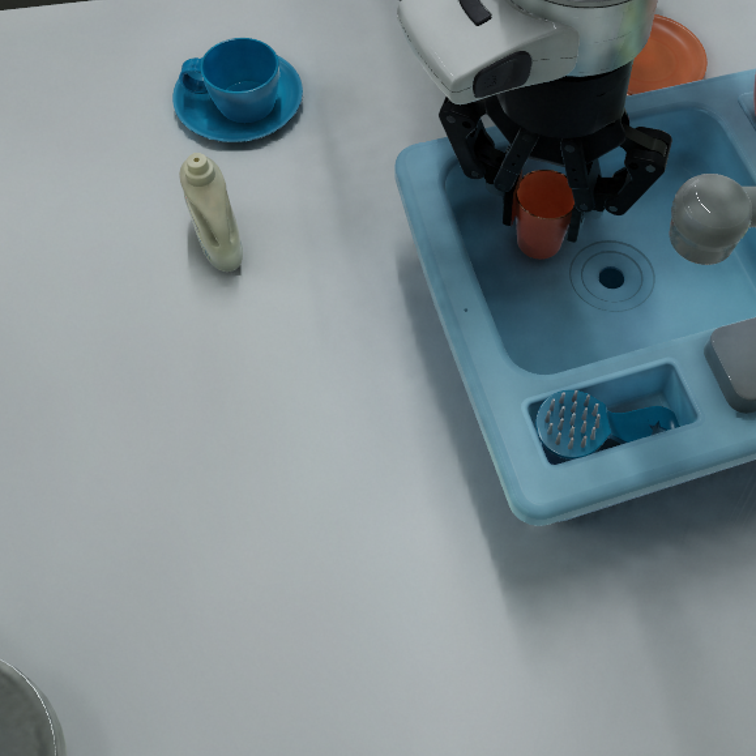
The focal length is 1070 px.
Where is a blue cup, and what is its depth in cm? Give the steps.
Position in the image: (233, 84)
Edges: (206, 53), (275, 100)
Apparent size = √((275 − 206)² + (100 − 53)²) = 83 px
Real size ≈ 6.2 cm
Distance = focal length × real size / apparent size = 1070 × 6.2 / 83 = 79.9 cm
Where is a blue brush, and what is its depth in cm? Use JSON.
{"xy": [566, 427], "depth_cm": 59.3}
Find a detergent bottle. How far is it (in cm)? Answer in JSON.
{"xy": [203, 206], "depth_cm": 70.4}
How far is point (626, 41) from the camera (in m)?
0.527
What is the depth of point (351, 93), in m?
0.857
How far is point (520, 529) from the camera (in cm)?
66.1
